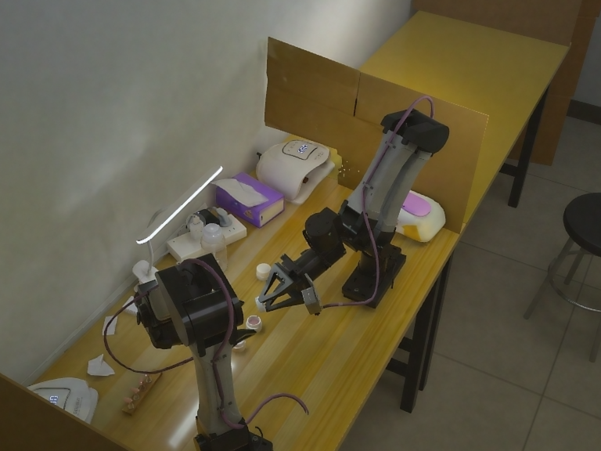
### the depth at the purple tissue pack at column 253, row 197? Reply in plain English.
About 1.95 m from the camera.

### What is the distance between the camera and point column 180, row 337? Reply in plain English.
1.16 m, roughly.

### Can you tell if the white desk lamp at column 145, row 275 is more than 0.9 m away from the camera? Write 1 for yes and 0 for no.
1

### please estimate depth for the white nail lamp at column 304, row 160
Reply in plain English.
Its depth is about 2.02 m.

